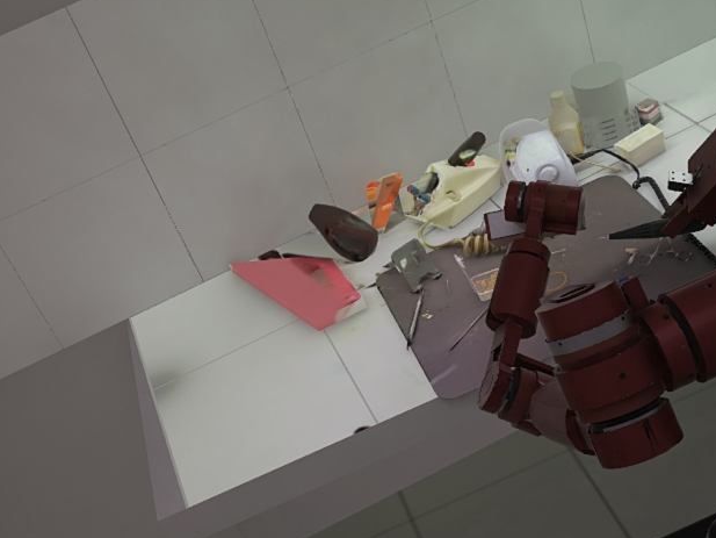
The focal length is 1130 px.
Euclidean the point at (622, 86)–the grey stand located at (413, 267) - 0.52m
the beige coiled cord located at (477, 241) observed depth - 1.98m
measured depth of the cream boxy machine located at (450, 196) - 2.08m
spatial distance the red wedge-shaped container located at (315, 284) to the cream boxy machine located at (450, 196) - 0.30m
